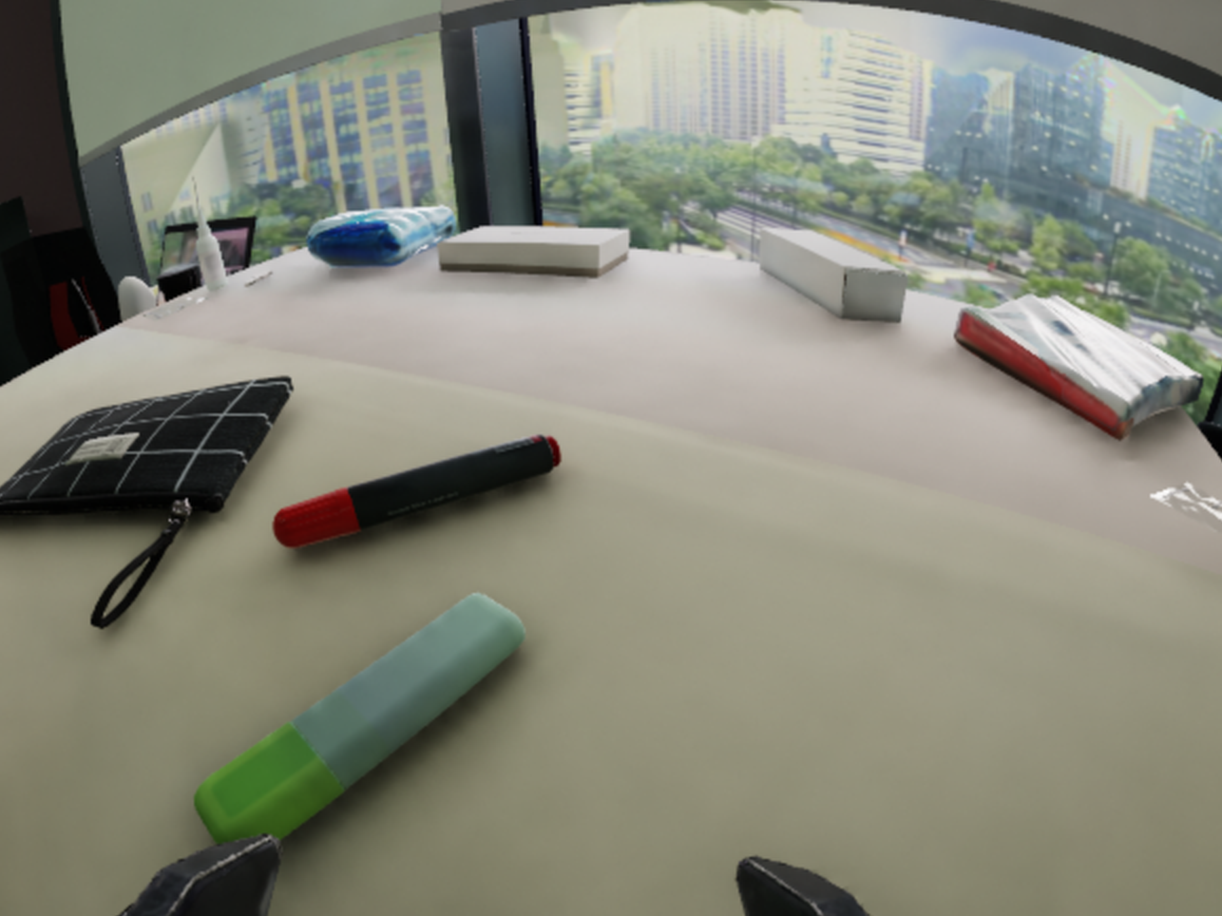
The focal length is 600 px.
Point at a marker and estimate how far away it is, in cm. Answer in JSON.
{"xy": [378, 499], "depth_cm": 23.4}
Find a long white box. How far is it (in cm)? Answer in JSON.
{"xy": [796, 252], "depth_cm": 48.5}
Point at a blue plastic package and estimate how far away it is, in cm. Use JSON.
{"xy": [334, 241], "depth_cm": 65.8}
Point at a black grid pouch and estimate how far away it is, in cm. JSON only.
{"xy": [191, 471], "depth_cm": 26.7}
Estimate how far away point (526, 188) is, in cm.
109.7
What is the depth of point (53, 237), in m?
1.076
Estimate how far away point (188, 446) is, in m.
0.283
